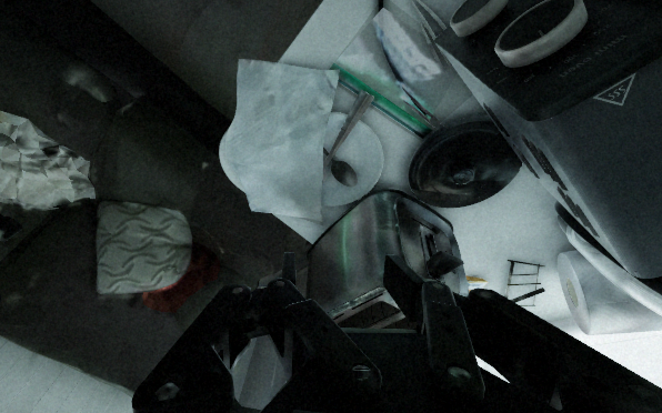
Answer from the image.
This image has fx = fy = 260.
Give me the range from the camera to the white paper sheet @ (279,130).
approx. 36.6 centimeters
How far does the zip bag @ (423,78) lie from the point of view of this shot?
approx. 33.5 centimeters
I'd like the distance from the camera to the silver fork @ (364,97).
approx. 34.3 centimeters
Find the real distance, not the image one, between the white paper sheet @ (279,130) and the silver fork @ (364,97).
approx. 12.5 centimeters
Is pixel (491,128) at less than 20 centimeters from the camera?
no
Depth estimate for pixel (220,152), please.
approx. 43.0 centimeters
